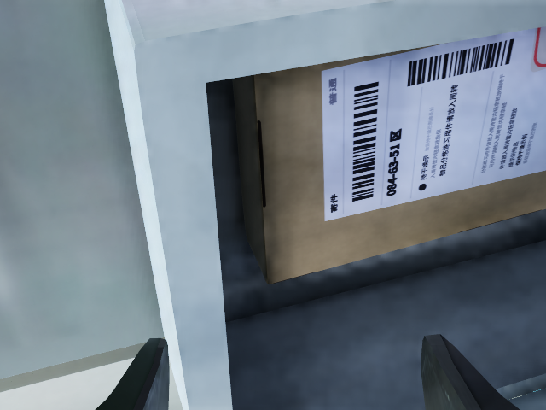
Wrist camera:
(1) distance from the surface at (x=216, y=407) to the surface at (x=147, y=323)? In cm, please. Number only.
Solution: 10.3
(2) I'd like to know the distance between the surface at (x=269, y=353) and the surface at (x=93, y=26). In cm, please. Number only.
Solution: 18.1
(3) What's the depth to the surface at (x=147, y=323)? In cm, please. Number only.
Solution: 32.0
